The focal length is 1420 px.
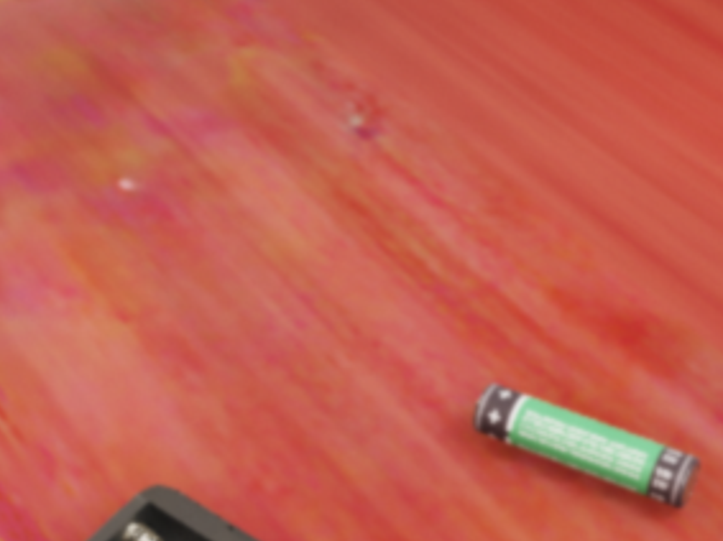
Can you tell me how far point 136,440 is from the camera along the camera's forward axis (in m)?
0.288

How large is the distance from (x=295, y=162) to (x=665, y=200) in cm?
8.9

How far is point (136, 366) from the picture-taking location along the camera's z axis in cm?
30.3

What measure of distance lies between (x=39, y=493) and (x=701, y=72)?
193 millimetres

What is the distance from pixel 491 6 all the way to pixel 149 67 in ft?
0.307

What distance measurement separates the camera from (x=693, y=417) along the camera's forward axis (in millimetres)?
280

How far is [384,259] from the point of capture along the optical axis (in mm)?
321

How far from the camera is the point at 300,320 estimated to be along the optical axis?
12.16 inches

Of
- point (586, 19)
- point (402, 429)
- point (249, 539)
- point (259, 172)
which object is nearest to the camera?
point (249, 539)

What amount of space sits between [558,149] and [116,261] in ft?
0.355

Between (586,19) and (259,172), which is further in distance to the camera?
(586,19)

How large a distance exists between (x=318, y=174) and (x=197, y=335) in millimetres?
57

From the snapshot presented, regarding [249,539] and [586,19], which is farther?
[586,19]

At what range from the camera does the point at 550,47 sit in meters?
0.373

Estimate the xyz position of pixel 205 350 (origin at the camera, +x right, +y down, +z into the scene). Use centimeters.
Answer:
(-3.3, 1.7, 30.5)

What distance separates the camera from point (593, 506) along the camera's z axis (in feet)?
0.874

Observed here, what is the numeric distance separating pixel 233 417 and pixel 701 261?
0.107 metres

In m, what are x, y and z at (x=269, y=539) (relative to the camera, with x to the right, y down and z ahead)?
(-0.017, 0.051, 0.267)

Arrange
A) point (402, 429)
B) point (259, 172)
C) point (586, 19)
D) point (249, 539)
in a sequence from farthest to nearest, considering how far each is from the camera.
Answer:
point (586, 19) > point (259, 172) > point (402, 429) > point (249, 539)

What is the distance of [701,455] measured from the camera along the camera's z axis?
273mm

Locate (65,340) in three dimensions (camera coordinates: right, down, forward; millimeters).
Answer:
(-65, 15, 311)

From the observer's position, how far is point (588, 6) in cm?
38.5
